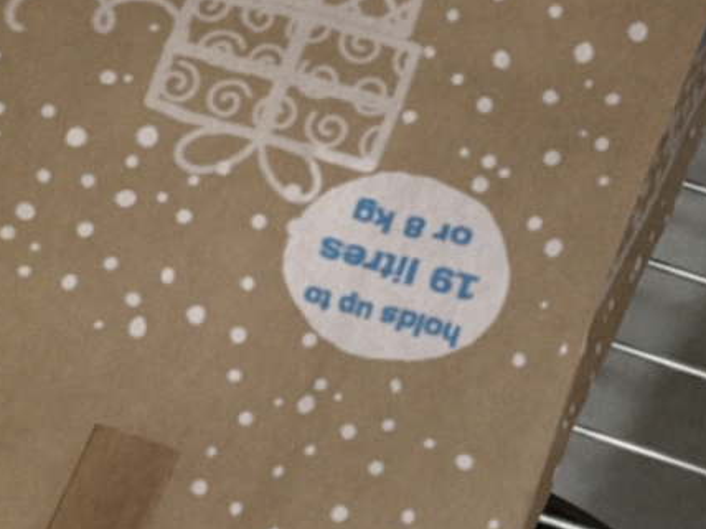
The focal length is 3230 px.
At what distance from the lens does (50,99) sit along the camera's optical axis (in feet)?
2.374

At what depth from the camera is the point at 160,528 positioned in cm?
67.3

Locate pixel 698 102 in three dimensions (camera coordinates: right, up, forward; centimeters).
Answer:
(9.4, 4.4, 88.8)

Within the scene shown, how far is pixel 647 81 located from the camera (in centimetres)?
71.5

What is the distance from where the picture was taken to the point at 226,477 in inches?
26.72

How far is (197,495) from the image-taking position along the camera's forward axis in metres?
0.677

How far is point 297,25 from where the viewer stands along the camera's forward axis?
2.388 ft

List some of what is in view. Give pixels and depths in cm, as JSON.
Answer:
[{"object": "brown paper bag", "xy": [22, 162], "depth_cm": 71.7}]

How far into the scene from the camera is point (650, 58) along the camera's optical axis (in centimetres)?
71.8

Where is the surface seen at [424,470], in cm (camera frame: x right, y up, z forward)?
(1.5, -4.3, 67.4)

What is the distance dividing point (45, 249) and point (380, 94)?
3.21 inches

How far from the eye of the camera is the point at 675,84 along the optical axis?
715 millimetres
